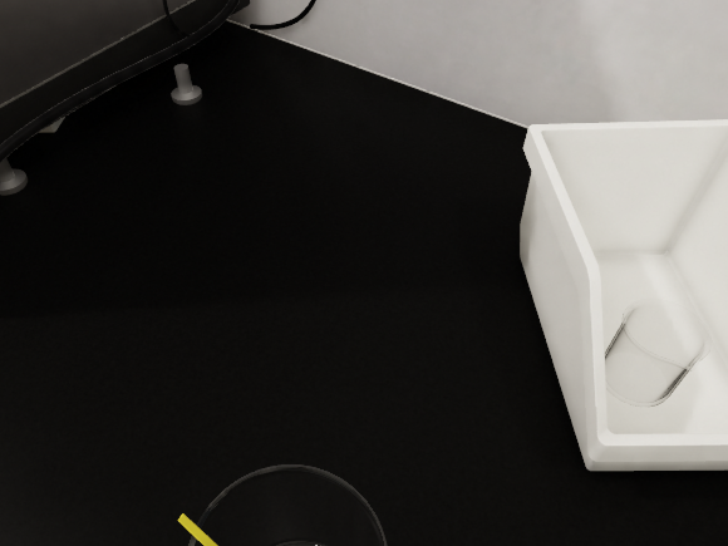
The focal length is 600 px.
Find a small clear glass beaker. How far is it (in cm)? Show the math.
Position in the image: (682, 338)
Endpoints: (632, 405), (679, 305)
Span in pixels = sqrt((679 - 632)**2 + (405 - 305)**2) = 110 px
Actual span ~ 7.1 cm
Depth = focal length * actual span / span in pixels = 600 * 7.1 / 110 = 38.7 cm
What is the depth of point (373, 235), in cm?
52.7
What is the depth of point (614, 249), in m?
0.492
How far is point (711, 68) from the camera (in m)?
0.491
